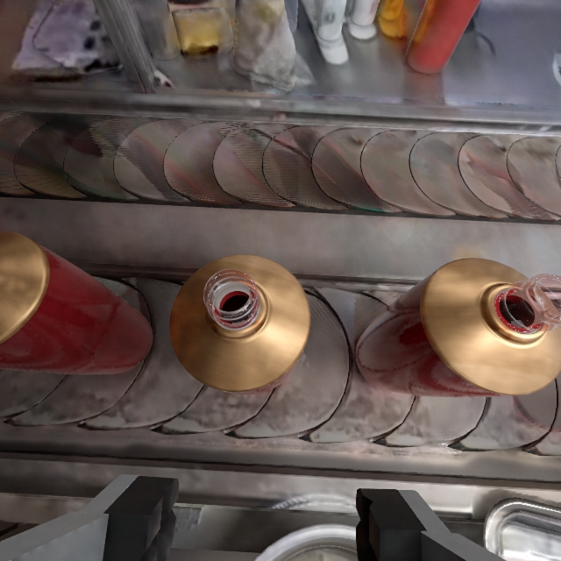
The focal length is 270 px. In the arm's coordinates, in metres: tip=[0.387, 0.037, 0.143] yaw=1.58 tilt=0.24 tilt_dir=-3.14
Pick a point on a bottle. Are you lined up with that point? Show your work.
Bottle: at (234, 303)
Going straight down, the gripper lands at: (274, 424)
Gap right in the image ≈ -0.034 m
Gap up in the image ≈ 0.090 m
Image right, in the arm's axes = (cos(yaw), sin(yaw)) = (cos(1.58), sin(1.58)) = (-0.009, 1.000)
Image up, in the arm's axes = (-sin(yaw), cos(yaw)) = (-1.000, -0.009)
Move = gap right * image right + gap up * image up = -0.034 * (-0.009, 1.000) + 0.090 * (-1.000, -0.009) = (-0.090, -0.035) m
Target = tip + move = (0.387, 0.037) + (-0.090, -0.035) = (0.297, 0.002) m
Distance to move = sqrt((-0.090)^2 + (-0.035)^2) = 0.097 m
Lined up (within 0.02 m)? 0.097 >= 0.02, so no
